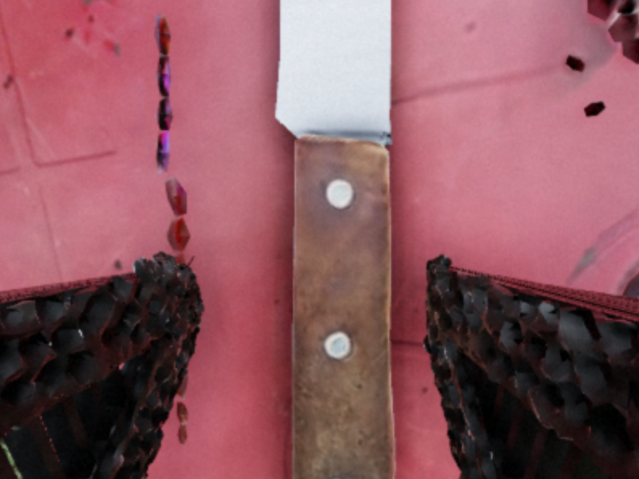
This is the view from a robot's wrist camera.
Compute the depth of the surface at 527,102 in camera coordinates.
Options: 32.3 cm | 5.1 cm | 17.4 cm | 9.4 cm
9.4 cm
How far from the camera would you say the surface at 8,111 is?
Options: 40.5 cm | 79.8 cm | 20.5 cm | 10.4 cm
10.4 cm
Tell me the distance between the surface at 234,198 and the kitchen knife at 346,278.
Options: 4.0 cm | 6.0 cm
4.0 cm
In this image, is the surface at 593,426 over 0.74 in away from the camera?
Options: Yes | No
Yes
